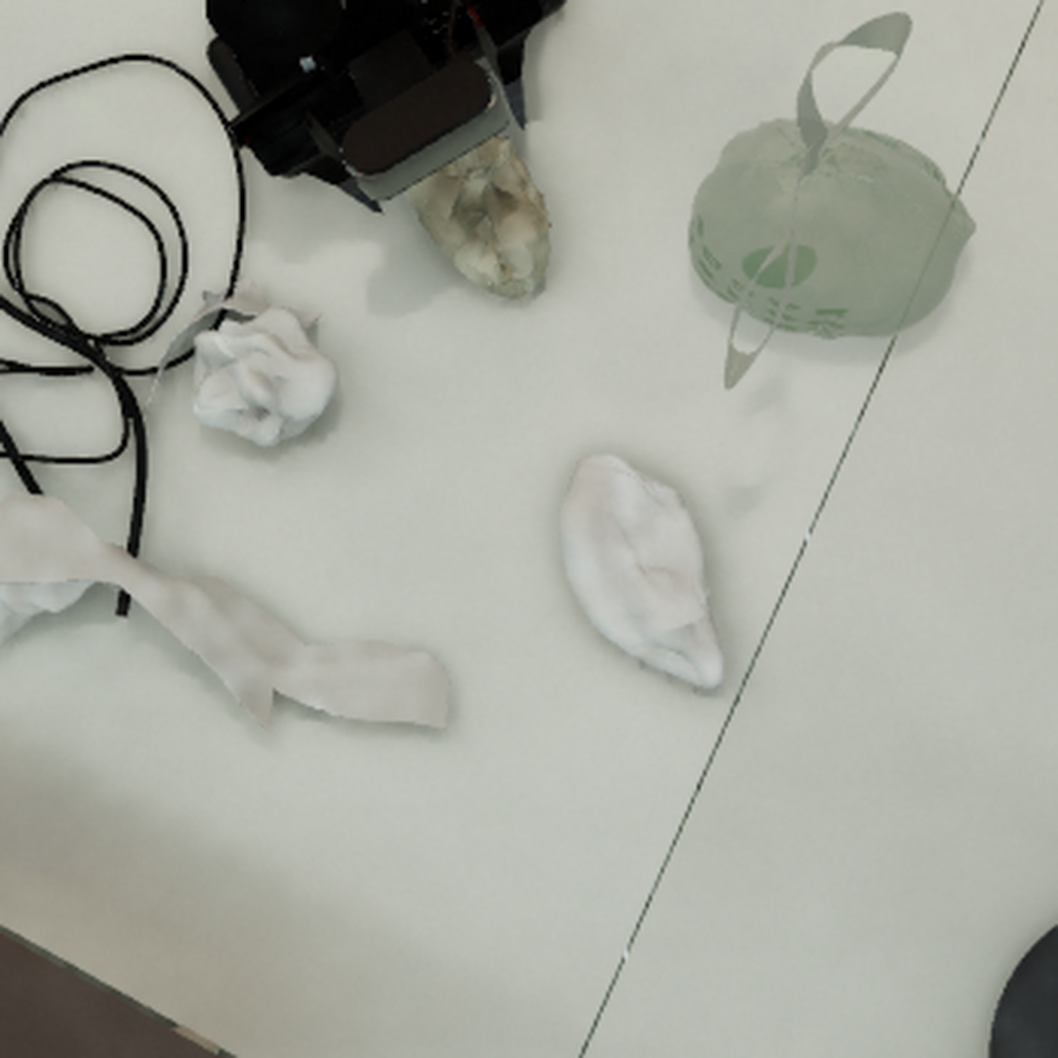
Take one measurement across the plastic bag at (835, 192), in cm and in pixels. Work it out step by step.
Actual size: about 12.1 cm
Edge pixels: (688, 239), (933, 162)
Size in pixels = sqrt((933 - 688)^2 + (239 - 162)^2) = 257 px
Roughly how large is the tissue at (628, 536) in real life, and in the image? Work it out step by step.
Actual size: about 10.6 cm
Edge pixels: (614, 454), (652, 666)
Size in pixels = sqrt((652 - 614)^2 + (666 - 454)^2) = 215 px
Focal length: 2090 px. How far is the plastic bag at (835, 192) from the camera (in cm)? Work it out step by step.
Depth = focal length * actual size / size in pixels = 2090 * 12.1 / 257 = 98.4 cm
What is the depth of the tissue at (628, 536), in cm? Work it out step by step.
Depth = focal length * actual size / size in pixels = 2090 * 10.6 / 215 = 103.0 cm
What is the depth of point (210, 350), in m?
1.079
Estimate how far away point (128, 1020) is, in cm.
103.1
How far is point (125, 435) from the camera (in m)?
1.133
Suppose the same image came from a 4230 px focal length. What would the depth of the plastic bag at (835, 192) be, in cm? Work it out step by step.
Depth = focal length * actual size / size in pixels = 4230 * 12.1 / 257 = 199.2 cm
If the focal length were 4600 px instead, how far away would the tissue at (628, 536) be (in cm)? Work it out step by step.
Depth = focal length * actual size / size in pixels = 4600 * 10.6 / 215 = 226.8 cm
